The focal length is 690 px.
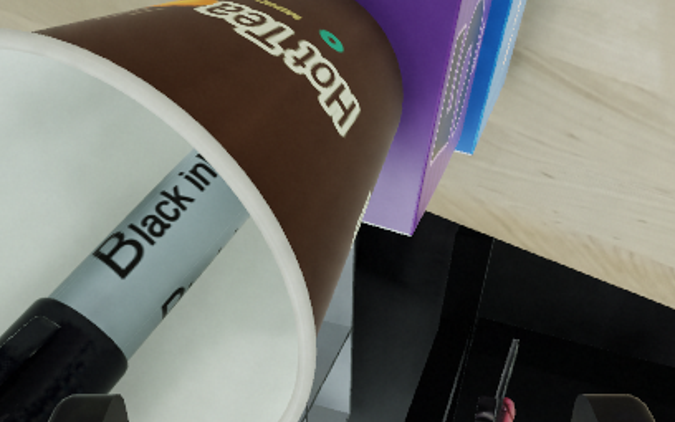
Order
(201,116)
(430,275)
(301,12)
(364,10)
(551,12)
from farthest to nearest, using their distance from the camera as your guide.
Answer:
(430,275) → (551,12) → (364,10) → (301,12) → (201,116)

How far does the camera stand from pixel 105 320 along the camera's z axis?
13.4cm

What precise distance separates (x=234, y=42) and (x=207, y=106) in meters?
0.03

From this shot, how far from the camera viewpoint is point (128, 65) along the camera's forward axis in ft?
0.33

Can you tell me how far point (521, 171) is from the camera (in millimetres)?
380

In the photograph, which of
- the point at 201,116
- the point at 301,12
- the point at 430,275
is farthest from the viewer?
the point at 430,275

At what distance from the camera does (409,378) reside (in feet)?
5.44

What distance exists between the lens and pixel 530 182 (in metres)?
0.38

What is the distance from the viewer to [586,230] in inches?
15.08

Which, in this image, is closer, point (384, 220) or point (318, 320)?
point (318, 320)

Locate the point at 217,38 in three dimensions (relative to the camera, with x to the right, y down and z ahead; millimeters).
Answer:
(-21, -30, 122)

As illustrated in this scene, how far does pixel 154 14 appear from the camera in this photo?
0.13 metres

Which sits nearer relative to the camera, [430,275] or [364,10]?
[364,10]

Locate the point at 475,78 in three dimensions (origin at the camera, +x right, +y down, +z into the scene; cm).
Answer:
(5.3, -5.1, 26.9)

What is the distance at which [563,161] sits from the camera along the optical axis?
0.37 m

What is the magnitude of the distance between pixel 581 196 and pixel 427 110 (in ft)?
0.69

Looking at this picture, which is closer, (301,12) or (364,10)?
(301,12)

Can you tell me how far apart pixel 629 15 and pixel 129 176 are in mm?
252

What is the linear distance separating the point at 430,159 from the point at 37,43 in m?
0.14

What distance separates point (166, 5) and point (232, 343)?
0.08 meters

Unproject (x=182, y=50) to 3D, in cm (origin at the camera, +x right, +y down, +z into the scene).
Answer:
(-2.5, -2.6, 11.2)

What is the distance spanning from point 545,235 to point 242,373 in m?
0.28

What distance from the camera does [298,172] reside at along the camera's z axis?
0.11 metres
